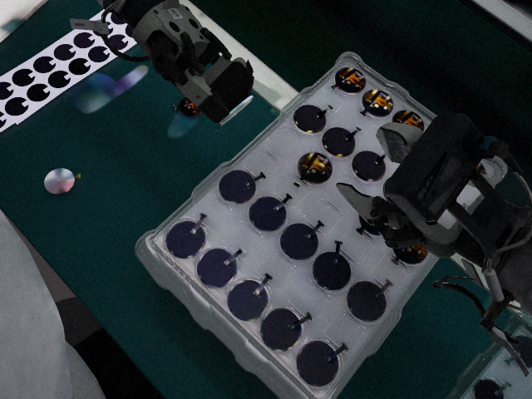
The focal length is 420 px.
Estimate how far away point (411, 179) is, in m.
0.264
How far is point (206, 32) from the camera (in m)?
0.449
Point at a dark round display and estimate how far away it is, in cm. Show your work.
Location: (265, 216)
Edge pixels: (251, 204), (285, 216)
Span in the image = sqrt((285 - 251)^2 + (216 - 204)^2) = 36 px
Physical span: about 4.4 cm
Depth = focal length * physical span / span in the image = 420 * 4.4 / 36 = 51.3 cm
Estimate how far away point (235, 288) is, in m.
0.476
